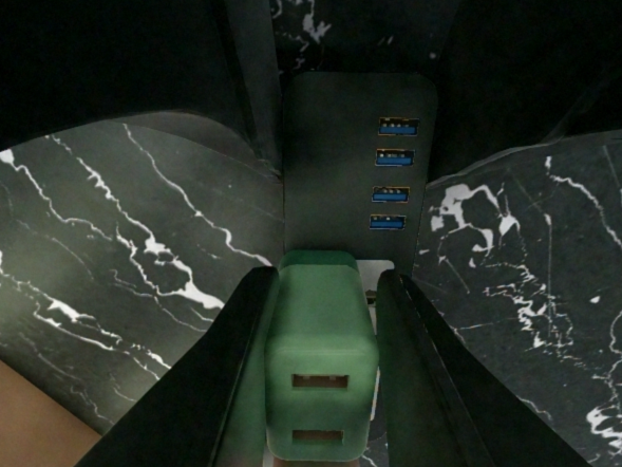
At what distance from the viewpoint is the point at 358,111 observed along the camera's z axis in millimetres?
84

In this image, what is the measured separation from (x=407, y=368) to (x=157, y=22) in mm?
64

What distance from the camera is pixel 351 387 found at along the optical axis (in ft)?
0.198

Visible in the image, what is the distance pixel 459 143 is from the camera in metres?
0.075

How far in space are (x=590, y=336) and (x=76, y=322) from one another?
0.290m

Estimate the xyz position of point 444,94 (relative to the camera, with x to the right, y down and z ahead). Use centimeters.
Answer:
(4.1, -4.3, 8.5)

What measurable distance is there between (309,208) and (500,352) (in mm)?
153

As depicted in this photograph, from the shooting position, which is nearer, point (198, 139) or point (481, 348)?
point (198, 139)

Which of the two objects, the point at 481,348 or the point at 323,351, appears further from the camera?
the point at 481,348

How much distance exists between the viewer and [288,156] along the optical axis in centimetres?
8.9

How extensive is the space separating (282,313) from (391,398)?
0.032 meters

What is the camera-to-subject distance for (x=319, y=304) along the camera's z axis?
0.068 metres

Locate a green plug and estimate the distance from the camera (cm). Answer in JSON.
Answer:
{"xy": [327, 389], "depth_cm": 6.2}

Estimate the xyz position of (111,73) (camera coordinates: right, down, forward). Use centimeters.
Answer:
(-1.5, -1.2, 2.1)

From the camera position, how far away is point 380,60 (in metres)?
0.108

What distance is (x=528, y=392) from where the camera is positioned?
176 millimetres

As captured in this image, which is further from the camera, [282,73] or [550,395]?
[550,395]

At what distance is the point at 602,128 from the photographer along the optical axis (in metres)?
0.041
